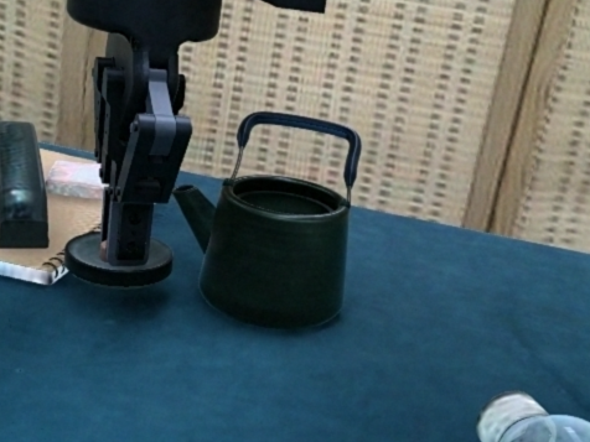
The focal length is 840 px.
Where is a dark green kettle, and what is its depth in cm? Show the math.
Location: (294, 228)
Edge pixels: (181, 209), (348, 229)
Size in pixels = √((348 − 181)² + (229 − 209)²) = 168 px
Actual size ≈ 9.9 cm
Depth = focal length × actual size / size in pixels = 840 × 9.9 / 168 = 49.5 cm
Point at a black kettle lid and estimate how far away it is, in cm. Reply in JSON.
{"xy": [89, 250], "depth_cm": 46.8}
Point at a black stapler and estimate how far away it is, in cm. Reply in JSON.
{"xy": [8, 191], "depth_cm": 49.7}
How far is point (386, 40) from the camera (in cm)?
88.1
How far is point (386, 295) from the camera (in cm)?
55.3
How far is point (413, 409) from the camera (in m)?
0.425
